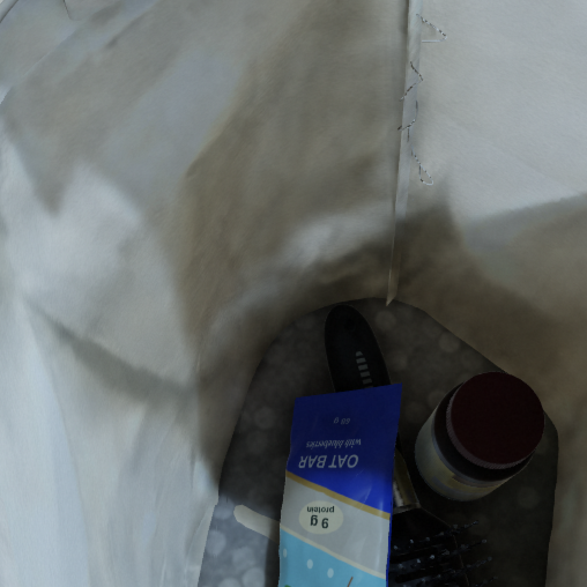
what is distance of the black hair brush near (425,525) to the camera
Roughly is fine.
50 centimeters

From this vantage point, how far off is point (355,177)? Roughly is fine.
47 centimeters

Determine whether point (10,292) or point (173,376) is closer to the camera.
Point (10,292)

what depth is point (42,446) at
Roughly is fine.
28 centimeters

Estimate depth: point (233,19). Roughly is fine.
32 centimeters

